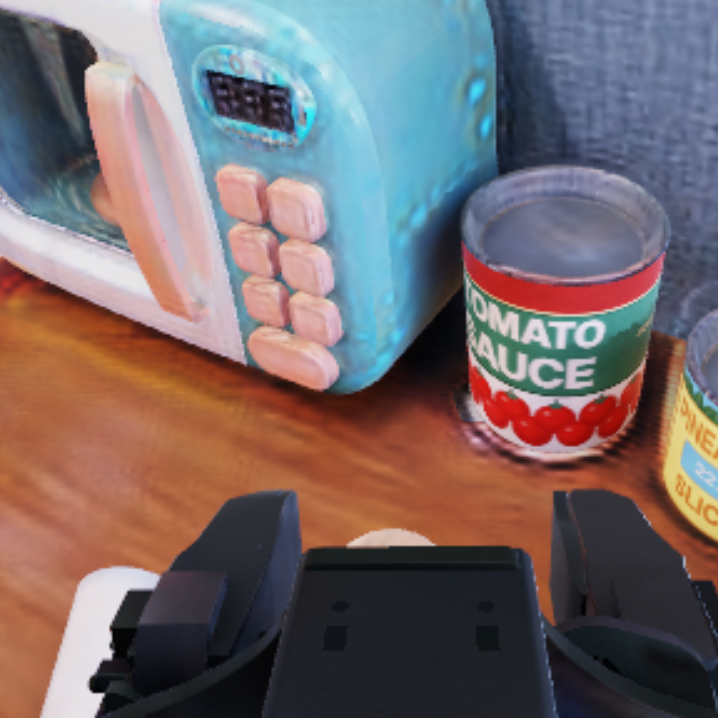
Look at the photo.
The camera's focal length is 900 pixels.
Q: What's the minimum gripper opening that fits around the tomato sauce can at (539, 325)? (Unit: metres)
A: approx. 0.064m
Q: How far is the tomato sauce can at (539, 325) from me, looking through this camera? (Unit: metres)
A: approx. 0.288m
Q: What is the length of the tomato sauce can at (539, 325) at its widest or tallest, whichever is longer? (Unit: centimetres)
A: approx. 10.3cm
